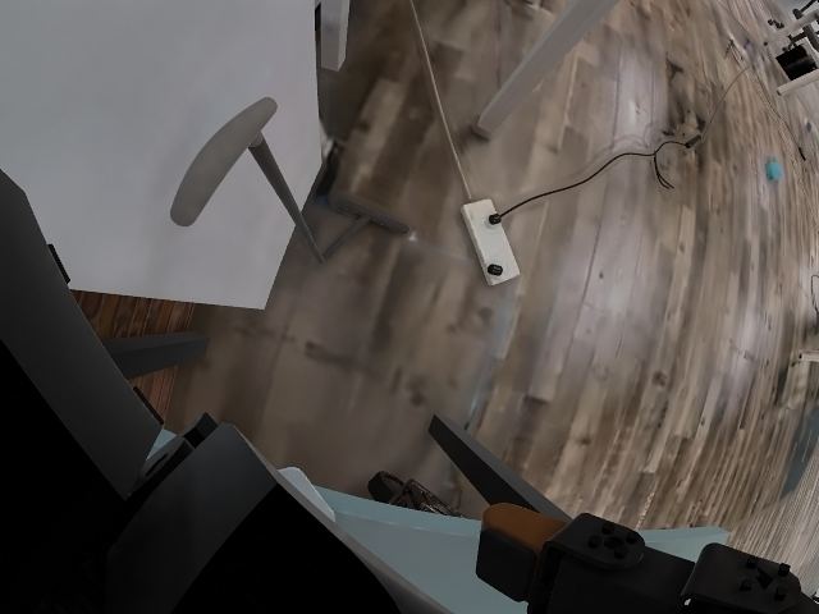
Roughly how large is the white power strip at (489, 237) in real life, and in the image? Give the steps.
True size ≈ 21.9 cm
Endpoints: (476, 202), (505, 280)
Size in pixels = √((505 - 476)² + (280 - 202)²) = 83 px
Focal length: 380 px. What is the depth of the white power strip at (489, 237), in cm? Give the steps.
Distance = focal length · true size / size in pixels = 380 · 21.9 / 83 = 100.3 cm
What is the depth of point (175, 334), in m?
0.70
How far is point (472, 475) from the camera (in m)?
0.62
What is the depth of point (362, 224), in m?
0.90
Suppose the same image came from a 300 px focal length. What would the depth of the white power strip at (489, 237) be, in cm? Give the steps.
Distance = focal length · true size / size in pixels = 300 · 21.9 / 83 = 79.2 cm
